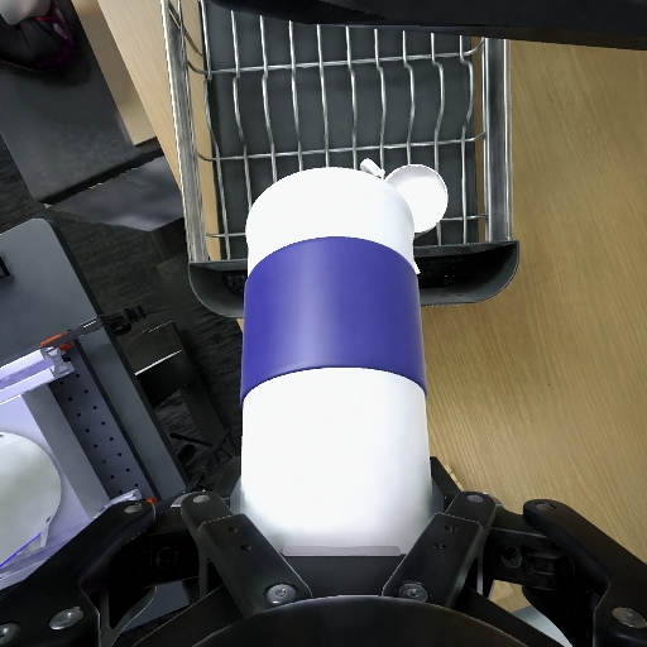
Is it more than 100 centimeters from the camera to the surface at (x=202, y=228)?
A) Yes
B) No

B

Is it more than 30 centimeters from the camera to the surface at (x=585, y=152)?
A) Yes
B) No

A

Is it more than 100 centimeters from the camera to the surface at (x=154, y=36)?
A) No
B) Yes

A

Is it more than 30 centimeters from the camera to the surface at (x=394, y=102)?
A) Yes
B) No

A

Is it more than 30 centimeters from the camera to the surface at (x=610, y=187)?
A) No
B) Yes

B

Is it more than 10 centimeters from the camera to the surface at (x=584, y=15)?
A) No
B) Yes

A

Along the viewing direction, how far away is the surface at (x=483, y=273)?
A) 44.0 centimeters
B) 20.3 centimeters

A

